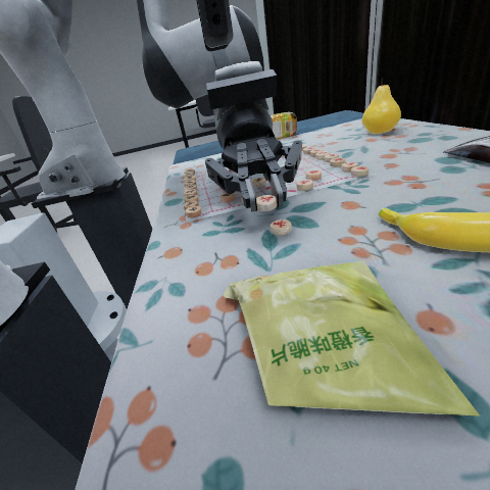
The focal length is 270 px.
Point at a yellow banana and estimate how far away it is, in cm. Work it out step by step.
Pixel: (464, 233)
Edge pixels: (463, 212), (464, 251)
Size in pixels = √((464 − 463)² + (251 − 212)²) = 39 px
Physical size ≈ 3.3 cm
Distance from the camera = focal length × physical size ÷ size in pixels = 270 × 3.3 ÷ 39 = 22.8 cm
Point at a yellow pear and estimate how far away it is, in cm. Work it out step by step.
Pixel: (383, 102)
Edge pixels: (370, 102), (400, 117)
Size in pixels = √((400 − 370)² + (117 − 102)²) = 34 px
Physical size ≈ 6.9 cm
Distance from the camera = focal length × physical size ÷ size in pixels = 270 × 6.9 ÷ 34 = 54.8 cm
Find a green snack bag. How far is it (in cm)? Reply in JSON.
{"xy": [325, 313], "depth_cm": 17.5}
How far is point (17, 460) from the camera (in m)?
0.315
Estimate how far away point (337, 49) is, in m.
0.966
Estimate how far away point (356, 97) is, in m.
0.980
